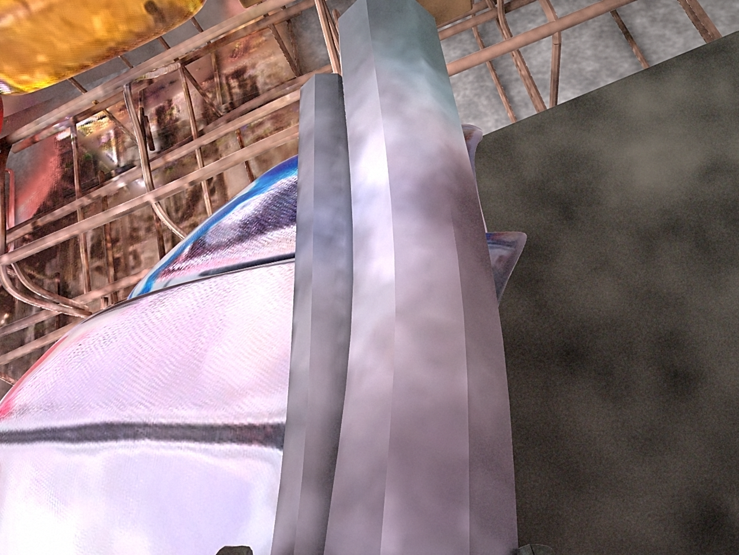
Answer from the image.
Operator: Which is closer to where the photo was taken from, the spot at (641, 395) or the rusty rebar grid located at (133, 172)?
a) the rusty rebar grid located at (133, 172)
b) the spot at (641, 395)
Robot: b)
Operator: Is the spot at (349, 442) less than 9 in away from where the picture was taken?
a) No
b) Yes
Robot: b)
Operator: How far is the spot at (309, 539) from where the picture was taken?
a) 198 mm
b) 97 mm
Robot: b)
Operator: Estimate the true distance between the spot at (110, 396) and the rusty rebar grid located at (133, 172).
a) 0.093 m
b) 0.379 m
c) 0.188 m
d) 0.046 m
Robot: b)
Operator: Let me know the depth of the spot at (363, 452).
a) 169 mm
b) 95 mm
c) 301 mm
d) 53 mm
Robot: b)
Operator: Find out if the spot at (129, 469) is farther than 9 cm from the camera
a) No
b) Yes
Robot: b)
